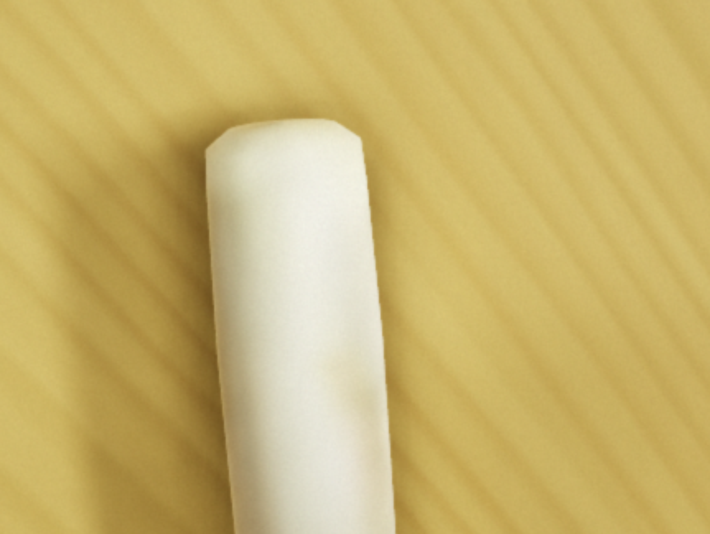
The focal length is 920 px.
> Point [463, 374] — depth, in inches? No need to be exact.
That's 4 in.
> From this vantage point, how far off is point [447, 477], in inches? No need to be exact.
4 in or so.
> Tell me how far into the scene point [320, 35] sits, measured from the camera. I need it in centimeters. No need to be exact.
I'd estimate 9 cm.
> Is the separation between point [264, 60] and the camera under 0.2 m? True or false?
True.
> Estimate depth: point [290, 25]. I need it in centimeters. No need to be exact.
It's about 9 cm away.
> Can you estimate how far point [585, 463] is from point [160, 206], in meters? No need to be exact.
Approximately 0.05 m.
